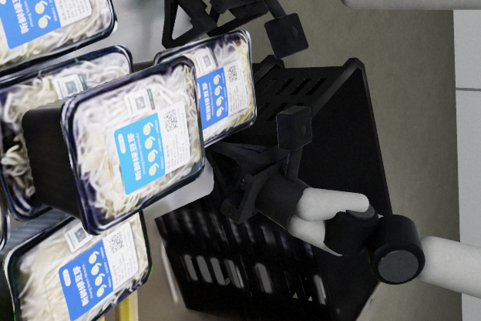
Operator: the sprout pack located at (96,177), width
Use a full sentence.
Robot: The estimated width of the sprout pack located at (96,177) is 17.4 cm.
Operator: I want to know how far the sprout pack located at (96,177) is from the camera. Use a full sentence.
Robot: The distance from the camera to the sprout pack located at (96,177) comes out to 74.3 cm.
